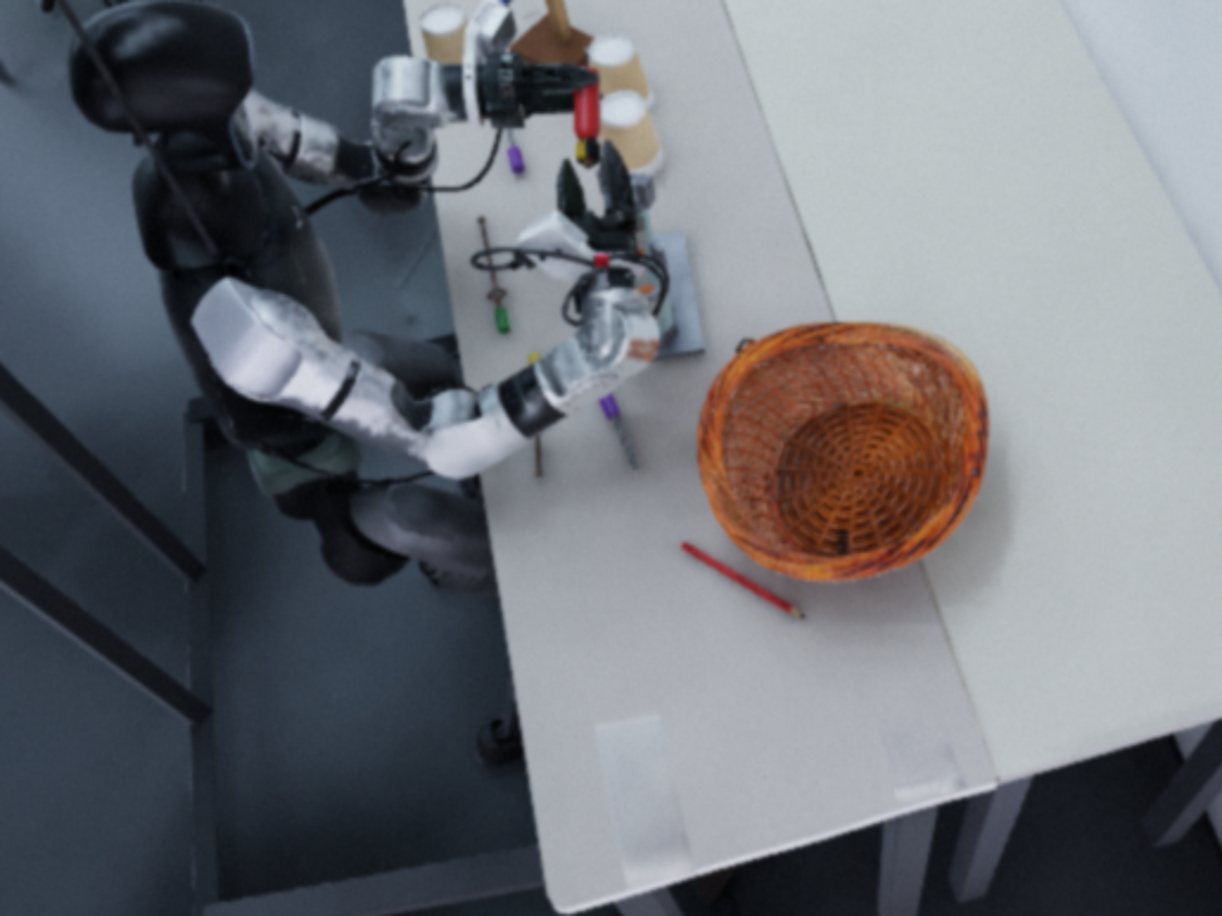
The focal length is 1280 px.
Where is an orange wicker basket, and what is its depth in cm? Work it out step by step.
Position in the image: (834, 518)
Endpoints: (697, 452), (986, 452)
Span in the image = 986 - 697 = 289 px
True span ≈ 26.8 cm
Depth = focal length × true span / span in the image = 1280 × 26.8 / 289 = 118.7 cm
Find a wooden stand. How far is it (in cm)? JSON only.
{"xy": [544, 41], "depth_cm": 158.3}
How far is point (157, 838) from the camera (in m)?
1.91
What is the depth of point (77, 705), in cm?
202.0
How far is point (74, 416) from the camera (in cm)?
230.1
